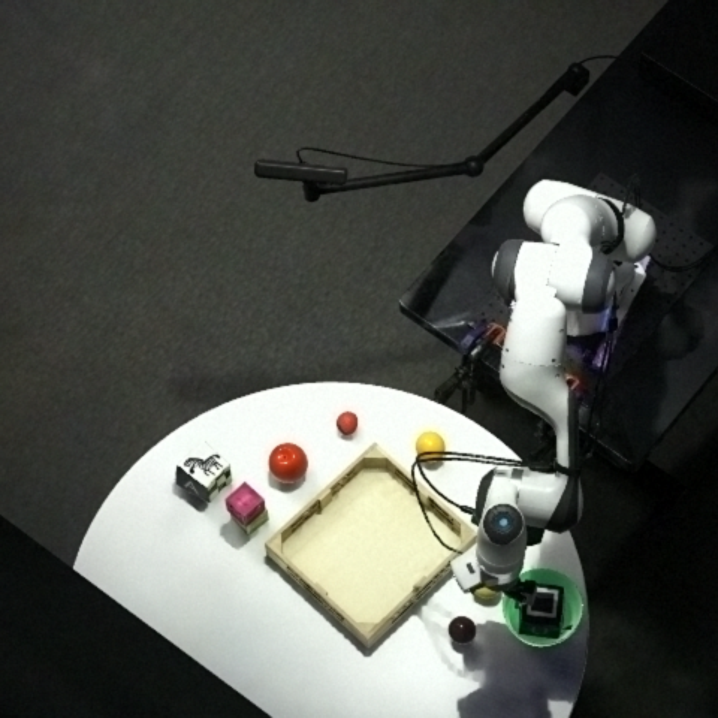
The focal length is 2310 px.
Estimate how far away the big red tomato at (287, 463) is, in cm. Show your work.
Actual span ≈ 7.6 cm
Opposite edges: (274, 477), (302, 449)
Span in pixels = √((302 − 274)² + (477 − 449)²) = 40 px
Distance from the camera = focal length × actual span / span in pixels = 2310 × 7.6 / 40 = 438.9 cm
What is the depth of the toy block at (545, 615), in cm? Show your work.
Actual span ≈ 10.0 cm
Opposite edges: (544, 637), (547, 585)
Span in pixels = √((547 − 544)² + (637 − 585)²) = 52 px
Distance from the camera = focal length × actual span / span in pixels = 2310 × 10.0 / 52 = 444.2 cm
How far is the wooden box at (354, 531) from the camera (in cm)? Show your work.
Actual span ≈ 29.0 cm
Opposite edges: (318, 493), (420, 599)
Span in pixels = √((420 − 318)² + (599 − 493)²) = 147 px
Distance from the camera = focal length × actual span / span in pixels = 2310 × 29.0 / 147 = 455.7 cm
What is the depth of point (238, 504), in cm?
441.9
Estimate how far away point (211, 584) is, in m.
4.454
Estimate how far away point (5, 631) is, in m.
2.963
